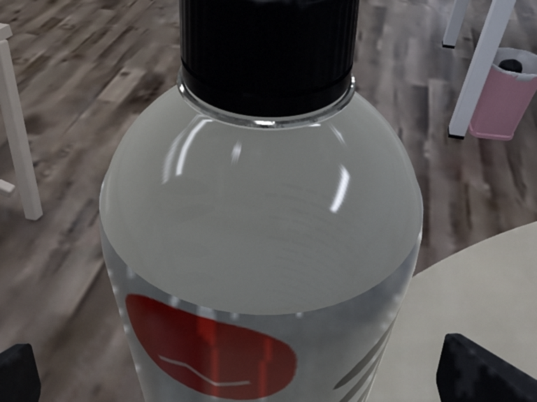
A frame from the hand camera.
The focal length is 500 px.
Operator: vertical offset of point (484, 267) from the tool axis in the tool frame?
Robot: The gripper should go 4.2 in down.
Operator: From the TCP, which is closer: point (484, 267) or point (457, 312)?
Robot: Nearer: point (457, 312)
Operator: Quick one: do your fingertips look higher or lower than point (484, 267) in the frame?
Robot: The fingertips are lower in the frame.
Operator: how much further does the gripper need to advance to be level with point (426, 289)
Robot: Approximately 6.7 in.
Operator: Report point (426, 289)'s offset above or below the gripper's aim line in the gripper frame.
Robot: Move 4.4 in down.
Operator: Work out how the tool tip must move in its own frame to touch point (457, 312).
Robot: Move 5.0 in right, 4.6 in down and 6.1 in forward.
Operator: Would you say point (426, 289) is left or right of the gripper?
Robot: Should be right.
